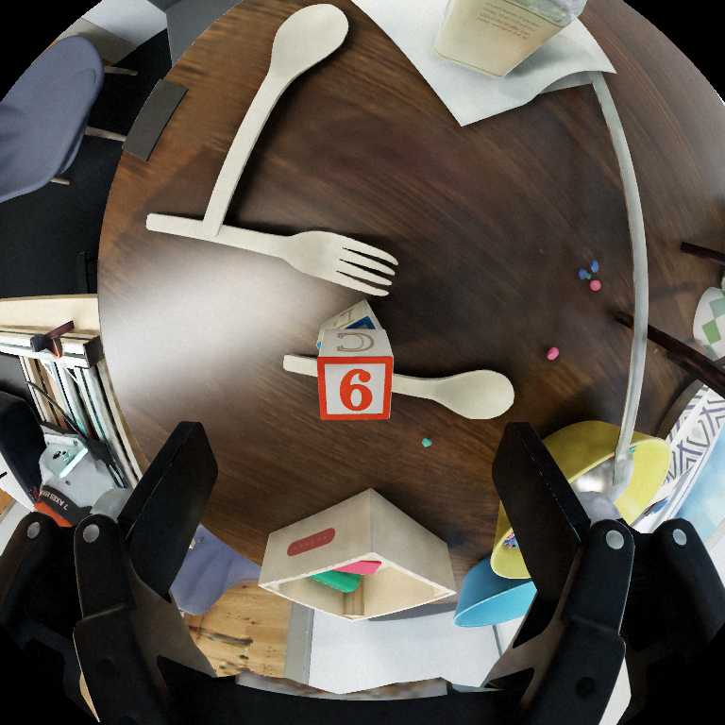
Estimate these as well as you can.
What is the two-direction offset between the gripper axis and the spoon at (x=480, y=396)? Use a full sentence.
To line the gripper up with the spoon at (x=480, y=396) in its own frame, it should move 81 millimeters right and 48 millimeters down.
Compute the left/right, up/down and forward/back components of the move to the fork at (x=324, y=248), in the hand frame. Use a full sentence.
In gripper coordinates, the offset from the fingertips to the fork is 17 millimeters left, 44 millimeters up and 87 millimeters forward.
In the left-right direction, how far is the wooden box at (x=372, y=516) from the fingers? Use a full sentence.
In the left-right direction, the wooden box at (x=372, y=516) is displaced from the claw by 10 millimeters right.
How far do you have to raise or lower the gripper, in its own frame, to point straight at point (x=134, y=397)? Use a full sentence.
For the arm to point straight at point (x=134, y=397), its up/down shift in gripper coordinates is 55 millimeters down.
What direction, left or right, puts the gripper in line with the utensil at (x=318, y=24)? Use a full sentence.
Measured against the claw, the utensil at (x=318, y=24) lies left.
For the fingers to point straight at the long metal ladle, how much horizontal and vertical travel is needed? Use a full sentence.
The in-plane displacement between the gripper axis and the long metal ladle amounts to 155 millimeters right and 62 millimeters down.
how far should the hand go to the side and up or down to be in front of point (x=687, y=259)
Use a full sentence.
Lining up the fingers on point (x=687, y=259) means moving them 273 millimeters right and 72 millimeters up.
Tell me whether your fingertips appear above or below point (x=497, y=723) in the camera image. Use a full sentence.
In the camera image, the fingertips are above point (x=497, y=723).
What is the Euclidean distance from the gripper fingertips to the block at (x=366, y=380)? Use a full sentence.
The Euclidean distance from the gripper fingertips to the block at (x=366, y=380) is 28 millimeters.
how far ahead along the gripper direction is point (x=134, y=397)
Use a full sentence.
Only counting the approach direction, point (x=134, y=397) is forward of the fingertip plane by 88 millimeters.
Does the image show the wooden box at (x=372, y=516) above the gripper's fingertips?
No.
